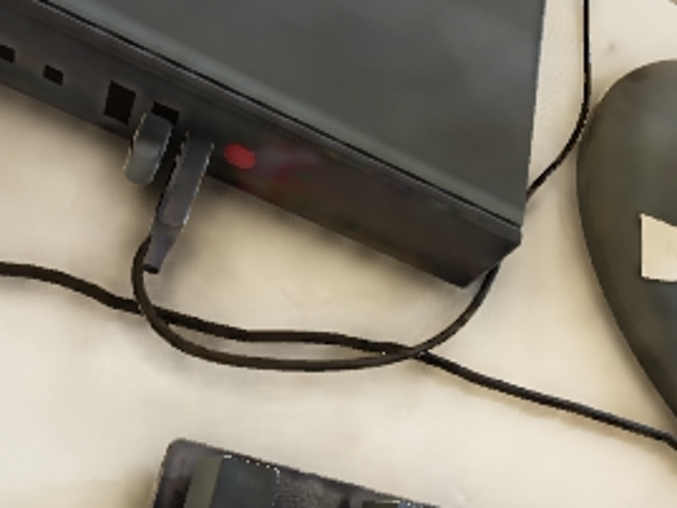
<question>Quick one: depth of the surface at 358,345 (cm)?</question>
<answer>20.6 cm.</answer>
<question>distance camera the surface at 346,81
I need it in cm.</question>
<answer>20.8 cm.</answer>
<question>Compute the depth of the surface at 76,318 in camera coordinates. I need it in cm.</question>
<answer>18.3 cm.</answer>
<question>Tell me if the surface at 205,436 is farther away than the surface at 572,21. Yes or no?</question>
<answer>No.</answer>
